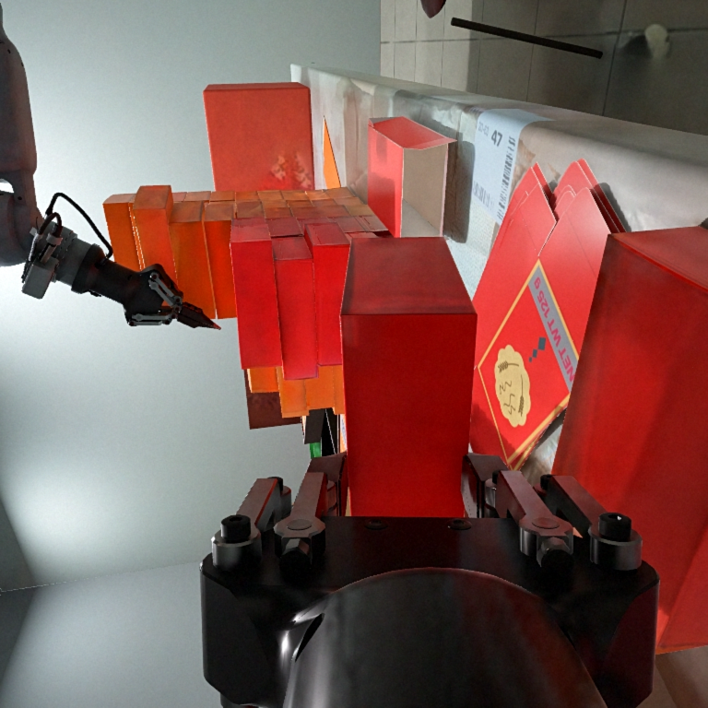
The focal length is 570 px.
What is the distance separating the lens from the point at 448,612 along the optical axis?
78 millimetres

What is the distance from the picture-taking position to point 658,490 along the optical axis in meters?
0.230

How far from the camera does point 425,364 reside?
0.189 m

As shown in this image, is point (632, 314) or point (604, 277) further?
point (604, 277)

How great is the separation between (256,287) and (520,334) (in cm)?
32.8

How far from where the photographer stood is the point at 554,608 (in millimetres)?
97

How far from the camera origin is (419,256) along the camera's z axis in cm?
24.0

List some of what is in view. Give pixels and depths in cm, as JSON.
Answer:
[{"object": "red box", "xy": [421, 305], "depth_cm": 18.9}]

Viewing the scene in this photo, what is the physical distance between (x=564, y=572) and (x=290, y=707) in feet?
0.200

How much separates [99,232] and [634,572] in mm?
727

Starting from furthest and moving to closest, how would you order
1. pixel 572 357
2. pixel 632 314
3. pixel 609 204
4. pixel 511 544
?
pixel 572 357 > pixel 609 204 > pixel 632 314 > pixel 511 544

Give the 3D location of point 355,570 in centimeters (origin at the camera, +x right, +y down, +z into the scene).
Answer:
(0.0, 4.3, 11.5)

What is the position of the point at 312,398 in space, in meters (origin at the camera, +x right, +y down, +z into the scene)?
(-0.071, 0.076, 0.971)

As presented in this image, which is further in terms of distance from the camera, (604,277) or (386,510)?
(604,277)

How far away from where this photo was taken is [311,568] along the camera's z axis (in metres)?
0.116

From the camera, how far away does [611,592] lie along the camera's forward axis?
4.20 inches

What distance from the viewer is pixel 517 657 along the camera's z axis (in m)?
0.070

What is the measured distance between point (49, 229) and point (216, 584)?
73.1 centimetres
